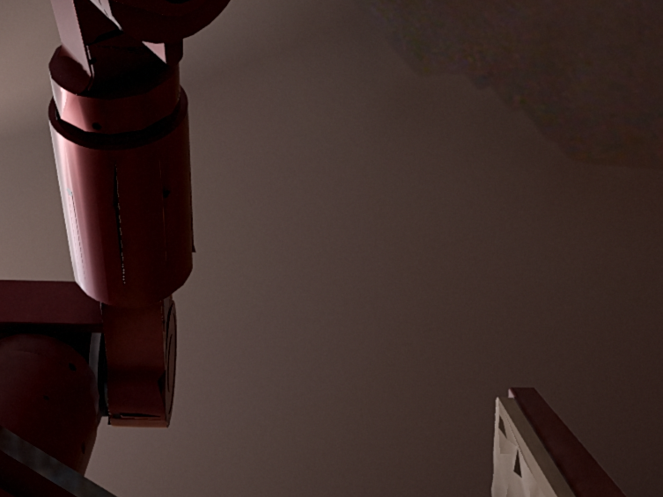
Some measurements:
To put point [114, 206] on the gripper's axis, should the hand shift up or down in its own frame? In the tool frame, the vertical direction toward point [114, 206] is down.
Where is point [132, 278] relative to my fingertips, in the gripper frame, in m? In the end effector's frame, the offset from the fingertips to point [132, 278] is 0.066 m to the left, 0.092 m down and 0.381 m forward.
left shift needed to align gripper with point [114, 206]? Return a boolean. True
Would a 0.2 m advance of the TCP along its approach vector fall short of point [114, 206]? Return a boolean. True
